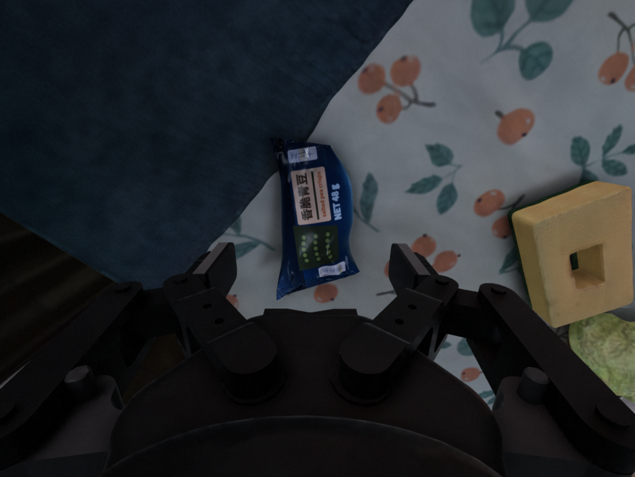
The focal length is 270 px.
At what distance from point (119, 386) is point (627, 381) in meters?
0.401

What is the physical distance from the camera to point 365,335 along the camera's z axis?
0.067 m

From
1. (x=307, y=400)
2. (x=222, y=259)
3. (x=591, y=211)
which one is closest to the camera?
(x=307, y=400)

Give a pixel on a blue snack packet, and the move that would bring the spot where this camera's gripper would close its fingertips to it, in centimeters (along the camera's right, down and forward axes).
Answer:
(321, 194), offset (0.6, -4.2, 4.5)

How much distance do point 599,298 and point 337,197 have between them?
0.784ft

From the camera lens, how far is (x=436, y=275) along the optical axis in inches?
4.35

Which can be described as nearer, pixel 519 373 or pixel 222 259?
pixel 519 373

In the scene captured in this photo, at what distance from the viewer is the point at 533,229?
0.686 feet

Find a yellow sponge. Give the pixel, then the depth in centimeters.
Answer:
(574, 217), 20.4 centimeters

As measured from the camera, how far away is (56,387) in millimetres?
62

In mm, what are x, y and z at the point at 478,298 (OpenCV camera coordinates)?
(60, 22, 102)

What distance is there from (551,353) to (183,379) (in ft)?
0.309

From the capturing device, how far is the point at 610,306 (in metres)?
0.234

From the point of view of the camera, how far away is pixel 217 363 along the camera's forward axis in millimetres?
63

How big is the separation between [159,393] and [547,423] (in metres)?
0.089

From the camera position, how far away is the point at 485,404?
6.1 cm

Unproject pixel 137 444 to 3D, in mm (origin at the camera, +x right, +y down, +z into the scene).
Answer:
(-34, 39, 52)

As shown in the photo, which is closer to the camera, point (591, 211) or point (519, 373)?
point (519, 373)

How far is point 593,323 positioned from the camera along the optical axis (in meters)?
0.262
